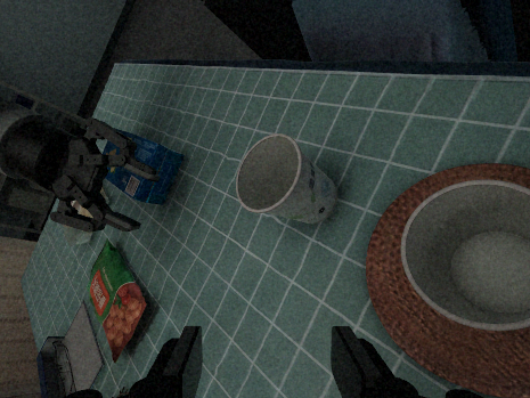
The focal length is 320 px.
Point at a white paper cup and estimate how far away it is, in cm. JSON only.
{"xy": [479, 257], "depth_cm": 21.9}
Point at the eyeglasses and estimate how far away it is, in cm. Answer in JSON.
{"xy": [59, 357], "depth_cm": 59.1}
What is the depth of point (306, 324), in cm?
30.2
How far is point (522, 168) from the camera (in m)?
0.22
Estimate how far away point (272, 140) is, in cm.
29.1
